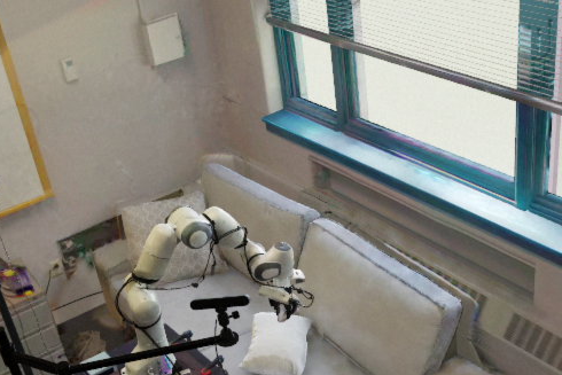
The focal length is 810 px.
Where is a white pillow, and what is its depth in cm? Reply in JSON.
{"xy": [287, 351], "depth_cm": 355.9}
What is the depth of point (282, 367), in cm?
353.5
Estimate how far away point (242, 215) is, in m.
4.25
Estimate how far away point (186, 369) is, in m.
3.21
